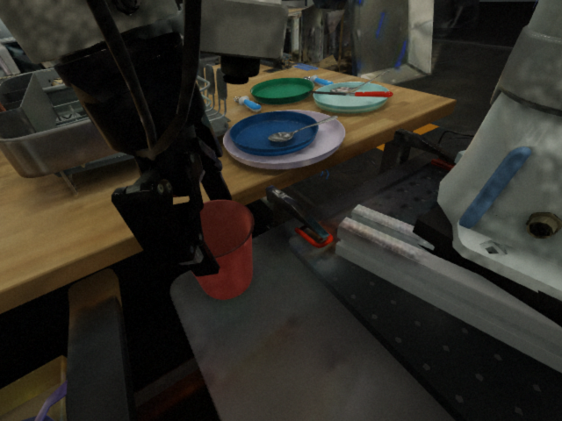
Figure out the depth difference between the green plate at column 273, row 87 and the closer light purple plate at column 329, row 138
295 mm
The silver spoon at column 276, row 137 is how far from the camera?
573 mm
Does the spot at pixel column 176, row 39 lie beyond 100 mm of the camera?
yes
